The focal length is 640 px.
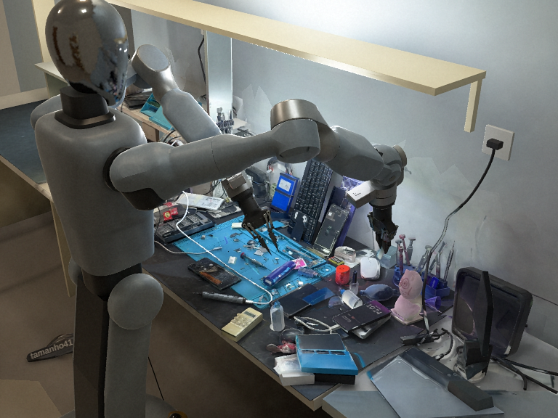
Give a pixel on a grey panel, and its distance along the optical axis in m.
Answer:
(442, 398), 1.456 m

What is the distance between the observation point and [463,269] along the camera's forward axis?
5.368 ft

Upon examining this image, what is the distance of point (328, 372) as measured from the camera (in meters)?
1.477

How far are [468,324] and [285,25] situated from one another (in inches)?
40.66

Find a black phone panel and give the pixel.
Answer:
(323, 243)

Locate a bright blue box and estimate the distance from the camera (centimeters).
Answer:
(337, 369), 147.0 centimeters

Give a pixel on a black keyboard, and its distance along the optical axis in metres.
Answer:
(320, 178), 2.009 metres

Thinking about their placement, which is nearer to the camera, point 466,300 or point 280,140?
point 280,140

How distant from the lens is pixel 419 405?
1.436 metres

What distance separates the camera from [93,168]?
4.448 feet

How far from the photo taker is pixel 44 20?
296.6 centimetres

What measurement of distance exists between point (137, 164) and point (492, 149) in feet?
2.860

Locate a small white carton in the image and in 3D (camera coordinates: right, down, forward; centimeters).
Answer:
(290, 380), at (2.6, 40.0, 147.8)

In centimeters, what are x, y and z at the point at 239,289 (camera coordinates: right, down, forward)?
(-11.4, 23.0, 182.2)

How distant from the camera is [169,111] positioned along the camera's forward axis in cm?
178.6

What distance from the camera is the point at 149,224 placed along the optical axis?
156.0 centimetres

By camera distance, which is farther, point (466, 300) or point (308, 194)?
point (308, 194)

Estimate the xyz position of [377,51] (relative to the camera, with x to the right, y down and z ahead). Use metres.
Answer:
(0.261, -0.417, 1.682)

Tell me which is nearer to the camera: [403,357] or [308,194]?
[403,357]

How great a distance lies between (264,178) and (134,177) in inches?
41.79

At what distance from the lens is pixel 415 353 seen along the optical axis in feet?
5.138

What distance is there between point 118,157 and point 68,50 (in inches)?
9.58

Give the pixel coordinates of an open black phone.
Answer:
(203, 270)
